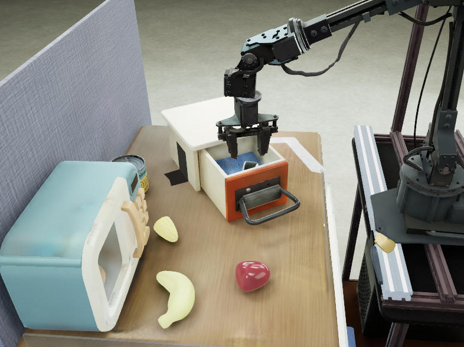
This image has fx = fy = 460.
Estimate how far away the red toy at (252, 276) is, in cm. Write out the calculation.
Physical size ~ 4.8 cm
Endpoints: (235, 276), (269, 276)
Apparent size = 269 - 235 = 34 px
Distance = focal length * physical size / apparent size = 460 * 4.8 / 34 = 64.9 cm
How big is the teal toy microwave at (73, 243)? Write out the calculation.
Physical size ~ 22.7 cm
Endpoints: (41, 329), (105, 162)
Apparent size = sqrt((105 - 41)**2 + (329 - 162)**2) = 179 px
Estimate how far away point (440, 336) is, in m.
1.143
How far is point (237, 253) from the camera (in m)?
0.713
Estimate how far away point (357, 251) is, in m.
1.662
